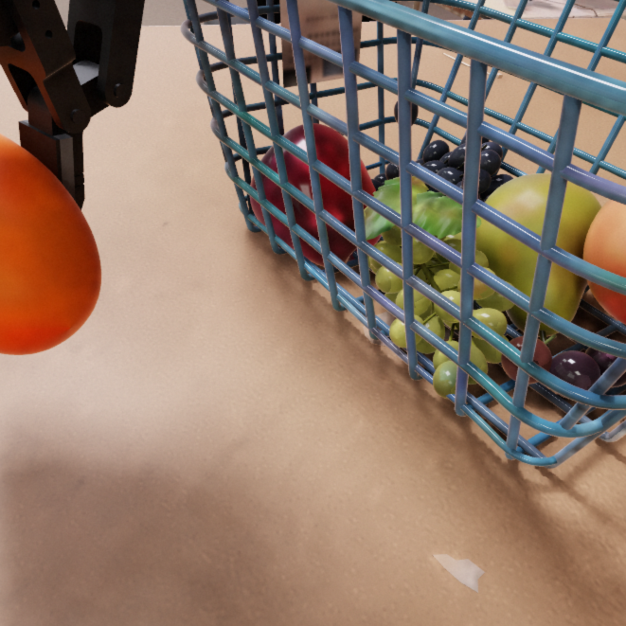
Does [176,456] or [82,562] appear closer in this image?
[82,562]

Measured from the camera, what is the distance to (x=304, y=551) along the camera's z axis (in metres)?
0.24

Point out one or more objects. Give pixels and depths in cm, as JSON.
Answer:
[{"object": "basket", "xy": [321, 27], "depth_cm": 40.0}, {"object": "orange fruit", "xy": [8, 283], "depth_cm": 18.0}]

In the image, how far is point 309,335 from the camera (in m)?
0.34

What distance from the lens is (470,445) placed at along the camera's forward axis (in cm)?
28.9

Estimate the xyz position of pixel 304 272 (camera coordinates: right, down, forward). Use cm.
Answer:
(-0.5, -2.3, 36.6)

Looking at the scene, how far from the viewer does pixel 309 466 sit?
27.1 centimetres

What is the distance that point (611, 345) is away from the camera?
0.652 ft

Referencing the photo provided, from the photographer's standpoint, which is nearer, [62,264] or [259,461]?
[62,264]

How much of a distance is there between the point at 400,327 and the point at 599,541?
120 millimetres

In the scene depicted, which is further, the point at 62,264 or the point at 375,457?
the point at 375,457

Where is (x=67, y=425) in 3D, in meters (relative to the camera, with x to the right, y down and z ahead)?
(-0.107, 0.049, 0.274)

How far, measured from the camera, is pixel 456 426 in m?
0.30

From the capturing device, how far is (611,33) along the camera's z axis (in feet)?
1.19

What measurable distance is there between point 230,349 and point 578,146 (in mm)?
403

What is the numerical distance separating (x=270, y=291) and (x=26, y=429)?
151 millimetres

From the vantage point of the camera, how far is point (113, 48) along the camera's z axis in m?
0.21

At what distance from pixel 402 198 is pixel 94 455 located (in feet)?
0.53
